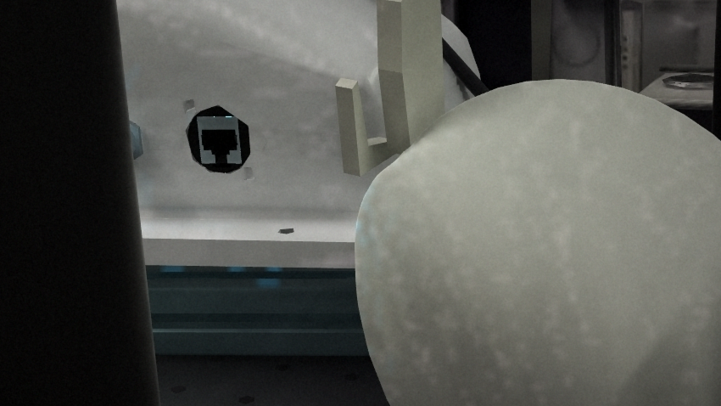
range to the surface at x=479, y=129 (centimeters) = 28.4
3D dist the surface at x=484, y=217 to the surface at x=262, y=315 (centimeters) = 16.7
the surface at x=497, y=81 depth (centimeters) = 232.0
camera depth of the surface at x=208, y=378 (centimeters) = 37.5
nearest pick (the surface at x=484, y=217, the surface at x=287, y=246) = surface at x=484, y=217
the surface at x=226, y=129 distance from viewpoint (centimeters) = 38.5
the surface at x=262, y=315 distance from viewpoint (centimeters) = 39.3
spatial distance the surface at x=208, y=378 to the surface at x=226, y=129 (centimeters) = 8.4
